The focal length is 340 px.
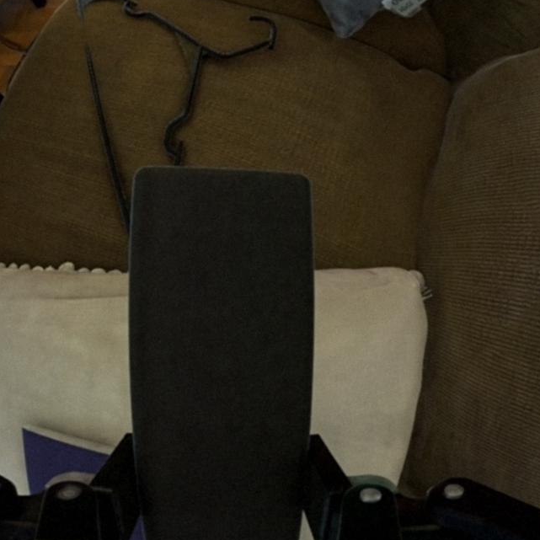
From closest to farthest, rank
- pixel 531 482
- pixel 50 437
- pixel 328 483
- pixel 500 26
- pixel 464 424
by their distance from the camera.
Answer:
1. pixel 328 483
2. pixel 50 437
3. pixel 531 482
4. pixel 464 424
5. pixel 500 26

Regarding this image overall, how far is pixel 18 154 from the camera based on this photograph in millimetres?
290

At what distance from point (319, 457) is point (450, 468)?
0.907 feet

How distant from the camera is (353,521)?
51 millimetres

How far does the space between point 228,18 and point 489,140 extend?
0.342 meters

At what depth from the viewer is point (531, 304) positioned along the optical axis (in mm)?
203

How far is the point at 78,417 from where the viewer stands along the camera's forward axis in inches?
6.82

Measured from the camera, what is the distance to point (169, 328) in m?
0.081

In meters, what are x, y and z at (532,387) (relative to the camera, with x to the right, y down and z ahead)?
(0.201, 0.087, 0.191)

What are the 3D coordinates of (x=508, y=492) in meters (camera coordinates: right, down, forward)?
(0.213, 0.190, 0.197)

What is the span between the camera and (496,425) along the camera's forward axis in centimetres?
21.6

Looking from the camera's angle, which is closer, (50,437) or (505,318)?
(50,437)

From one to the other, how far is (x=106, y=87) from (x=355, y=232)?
328 millimetres

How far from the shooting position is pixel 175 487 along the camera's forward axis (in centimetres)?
7.8

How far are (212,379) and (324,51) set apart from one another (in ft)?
1.370

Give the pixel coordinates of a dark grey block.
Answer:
(187, 384)

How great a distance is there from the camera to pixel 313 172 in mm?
351

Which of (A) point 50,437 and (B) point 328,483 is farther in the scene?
(A) point 50,437
